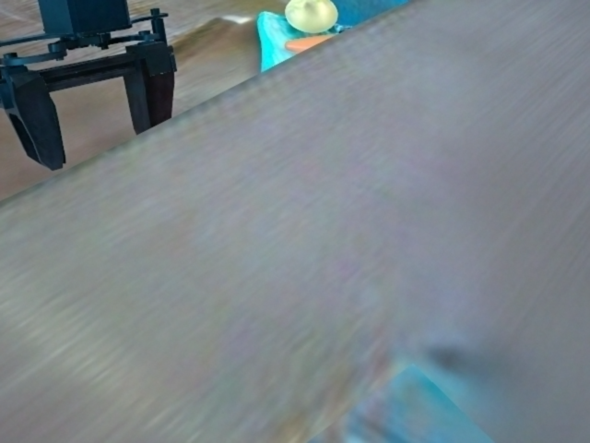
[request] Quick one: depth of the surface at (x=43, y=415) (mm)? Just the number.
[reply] 179
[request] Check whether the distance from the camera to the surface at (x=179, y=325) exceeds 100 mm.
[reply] yes
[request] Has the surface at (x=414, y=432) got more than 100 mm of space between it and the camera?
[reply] yes
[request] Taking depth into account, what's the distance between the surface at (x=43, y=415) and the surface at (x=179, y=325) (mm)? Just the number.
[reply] 46
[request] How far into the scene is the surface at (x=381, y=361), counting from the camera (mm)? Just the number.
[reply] 214
